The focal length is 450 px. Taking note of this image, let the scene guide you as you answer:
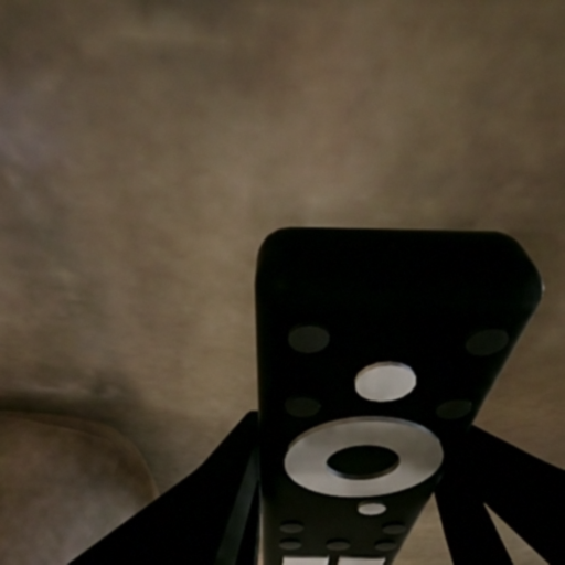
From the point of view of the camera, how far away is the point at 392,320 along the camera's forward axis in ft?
0.192

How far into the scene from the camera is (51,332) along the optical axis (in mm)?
129

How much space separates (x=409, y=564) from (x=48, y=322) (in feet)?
0.836

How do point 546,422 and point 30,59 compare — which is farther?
point 546,422

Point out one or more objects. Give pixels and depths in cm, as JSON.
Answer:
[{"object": "black remote control", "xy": [406, 310], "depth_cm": 5.7}]

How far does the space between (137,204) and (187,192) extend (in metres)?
0.012

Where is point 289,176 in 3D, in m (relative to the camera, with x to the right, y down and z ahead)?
(0.002, -0.023, 0.095)

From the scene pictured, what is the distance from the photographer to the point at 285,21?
0.075 m

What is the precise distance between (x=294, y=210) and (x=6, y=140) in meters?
0.060

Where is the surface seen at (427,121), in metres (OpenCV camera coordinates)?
(0.028, -0.031, 0.087)

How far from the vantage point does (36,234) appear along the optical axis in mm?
106

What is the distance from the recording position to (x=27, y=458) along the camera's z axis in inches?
4.80

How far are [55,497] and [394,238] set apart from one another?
0.368 ft

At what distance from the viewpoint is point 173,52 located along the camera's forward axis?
7.9 centimetres

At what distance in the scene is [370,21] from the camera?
75 mm

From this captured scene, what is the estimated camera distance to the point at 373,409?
73 millimetres

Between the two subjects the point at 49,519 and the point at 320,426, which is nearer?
the point at 320,426

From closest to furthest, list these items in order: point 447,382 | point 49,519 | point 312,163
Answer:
1. point 447,382
2. point 312,163
3. point 49,519
